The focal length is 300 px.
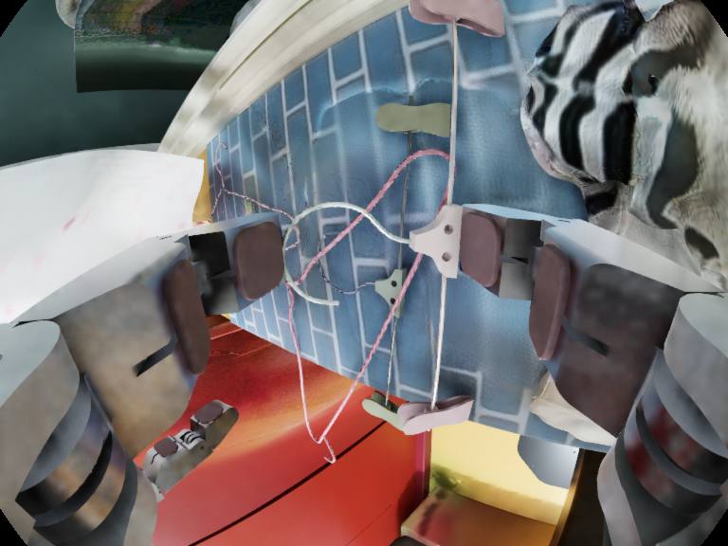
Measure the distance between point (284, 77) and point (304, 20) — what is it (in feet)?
0.269

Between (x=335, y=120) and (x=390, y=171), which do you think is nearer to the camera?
(x=390, y=171)

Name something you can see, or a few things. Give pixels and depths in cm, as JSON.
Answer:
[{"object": "pale pink clothes hanger", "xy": [434, 10], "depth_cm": 10.0}, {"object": "pink wire hanger", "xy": [401, 295], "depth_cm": 20.8}]

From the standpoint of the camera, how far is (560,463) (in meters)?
0.617

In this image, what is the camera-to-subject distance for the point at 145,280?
0.168ft

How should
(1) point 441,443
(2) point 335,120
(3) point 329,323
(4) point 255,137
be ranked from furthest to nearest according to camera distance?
(1) point 441,443 → (4) point 255,137 → (3) point 329,323 → (2) point 335,120

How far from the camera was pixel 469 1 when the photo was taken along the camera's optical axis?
100 millimetres

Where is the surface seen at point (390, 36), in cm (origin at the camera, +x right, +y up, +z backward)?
(1.9, 17.4, -17.2)

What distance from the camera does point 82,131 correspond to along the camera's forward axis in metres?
0.744

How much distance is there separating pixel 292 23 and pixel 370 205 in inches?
6.93

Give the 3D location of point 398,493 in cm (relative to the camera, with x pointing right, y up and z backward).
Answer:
(17.1, -109.0, -119.3)

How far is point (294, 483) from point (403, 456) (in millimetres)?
616

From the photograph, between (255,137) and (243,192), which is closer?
(255,137)

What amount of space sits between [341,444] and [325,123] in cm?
96.0

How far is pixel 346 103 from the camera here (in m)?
0.215

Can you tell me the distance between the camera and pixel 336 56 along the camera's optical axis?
208mm

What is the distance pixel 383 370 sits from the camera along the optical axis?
256mm

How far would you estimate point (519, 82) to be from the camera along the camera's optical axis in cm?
12.8
